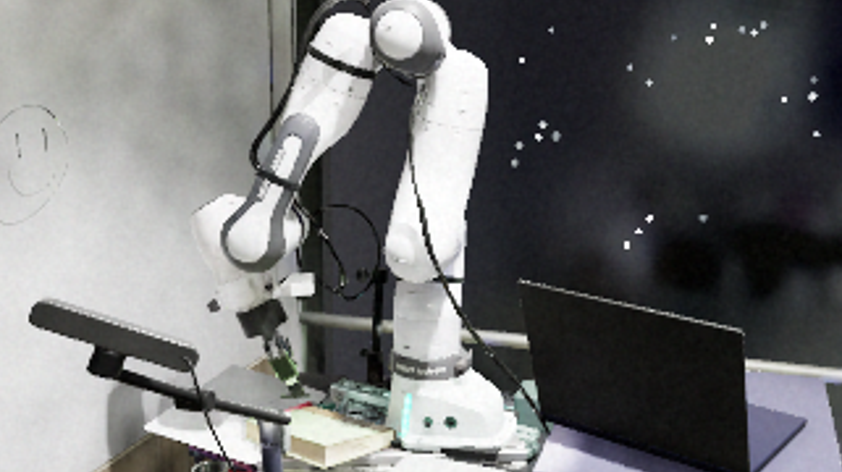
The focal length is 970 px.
the laptop major axis length: 1.5 feet
line length the laptop at 664,397 to the green book at 310,433: 1.9 feet
